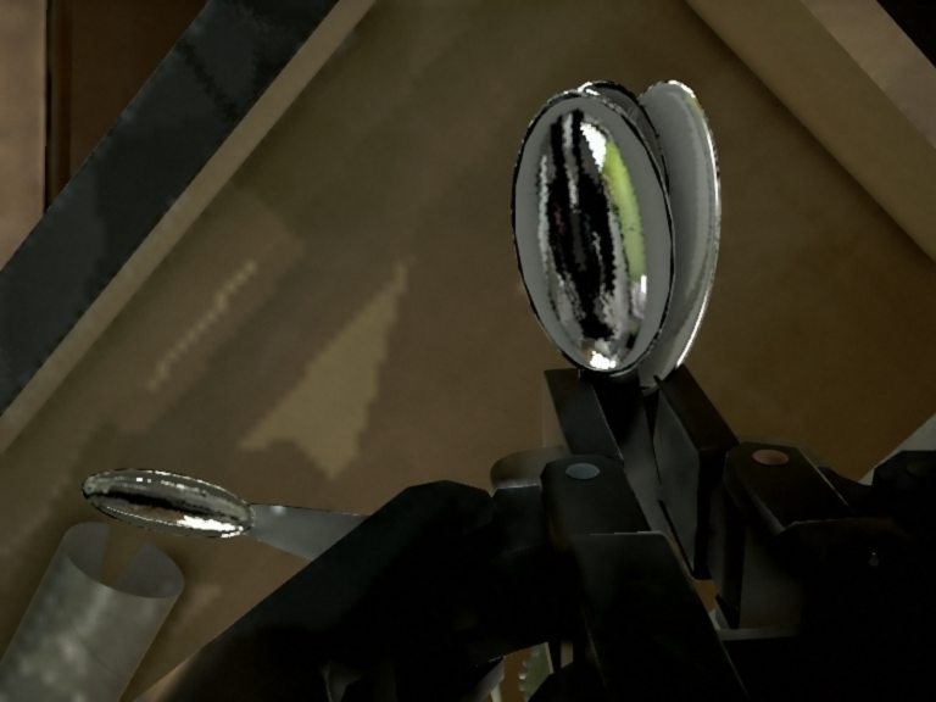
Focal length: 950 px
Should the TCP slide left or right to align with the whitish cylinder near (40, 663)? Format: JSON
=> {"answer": "left"}
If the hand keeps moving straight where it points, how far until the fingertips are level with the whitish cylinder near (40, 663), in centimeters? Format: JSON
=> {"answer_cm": 14.0}
